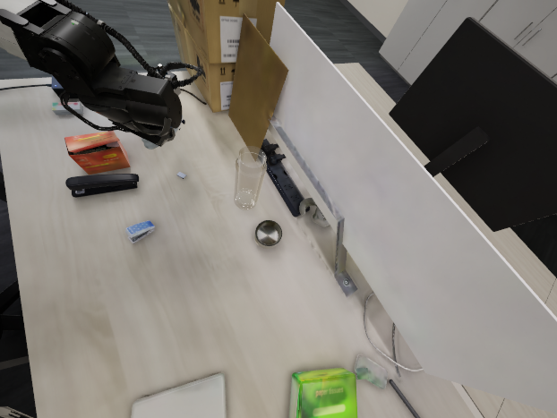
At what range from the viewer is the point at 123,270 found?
489mm

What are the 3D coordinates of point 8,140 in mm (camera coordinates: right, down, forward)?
(-642, -173, 559)

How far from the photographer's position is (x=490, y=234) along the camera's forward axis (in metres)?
0.763

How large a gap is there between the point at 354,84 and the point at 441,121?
585 millimetres

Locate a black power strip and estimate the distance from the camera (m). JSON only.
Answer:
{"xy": [280, 178], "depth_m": 0.650}

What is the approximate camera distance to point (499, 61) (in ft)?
1.443

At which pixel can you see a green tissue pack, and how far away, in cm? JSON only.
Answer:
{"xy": [318, 392], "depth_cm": 40.9}

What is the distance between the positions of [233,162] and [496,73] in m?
0.759

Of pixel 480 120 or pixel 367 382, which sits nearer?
pixel 367 382

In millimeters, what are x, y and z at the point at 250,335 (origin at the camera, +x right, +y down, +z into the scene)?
(-55, 276, 479)

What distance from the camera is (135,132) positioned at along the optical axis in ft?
1.429

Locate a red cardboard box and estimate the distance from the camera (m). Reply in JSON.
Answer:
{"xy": [78, 141], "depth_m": 0.503}

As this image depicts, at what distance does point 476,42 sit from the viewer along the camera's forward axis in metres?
0.461

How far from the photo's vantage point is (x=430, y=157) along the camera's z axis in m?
0.666

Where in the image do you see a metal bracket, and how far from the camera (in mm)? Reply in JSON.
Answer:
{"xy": [343, 276], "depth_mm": 570}

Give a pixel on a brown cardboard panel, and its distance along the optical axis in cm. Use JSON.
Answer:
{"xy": [258, 79], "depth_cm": 52.1}

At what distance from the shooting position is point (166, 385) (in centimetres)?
42.5

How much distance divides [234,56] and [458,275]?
73.0 cm

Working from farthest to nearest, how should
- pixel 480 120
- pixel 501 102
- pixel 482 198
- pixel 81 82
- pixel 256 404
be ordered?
pixel 482 198
pixel 480 120
pixel 501 102
pixel 256 404
pixel 81 82

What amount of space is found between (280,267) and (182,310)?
0.771ft

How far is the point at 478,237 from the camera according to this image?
0.778ft

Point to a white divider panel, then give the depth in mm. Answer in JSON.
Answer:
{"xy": [457, 324], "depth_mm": 312}

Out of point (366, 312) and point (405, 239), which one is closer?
point (405, 239)
